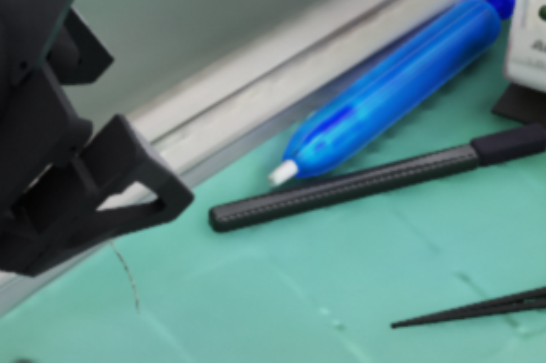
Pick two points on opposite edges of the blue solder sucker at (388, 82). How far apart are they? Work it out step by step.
Actual size ≈ 2.7 cm
Edge pixels: (375, 65), (409, 110)
Apparent size = √((409 − 375)² + (110 − 65)²) = 56 px
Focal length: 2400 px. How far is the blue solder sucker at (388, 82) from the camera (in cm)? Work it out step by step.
Distance = focal length × actual size ÷ apparent size = 2400 × 2.7 ÷ 56 = 115.7 cm
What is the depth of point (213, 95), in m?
1.139
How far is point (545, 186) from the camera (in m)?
1.121
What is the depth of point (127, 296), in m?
1.053
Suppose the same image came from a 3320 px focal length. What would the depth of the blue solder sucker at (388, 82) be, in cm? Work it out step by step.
Distance = focal length × actual size ÷ apparent size = 3320 × 2.7 ÷ 56 = 160.1 cm
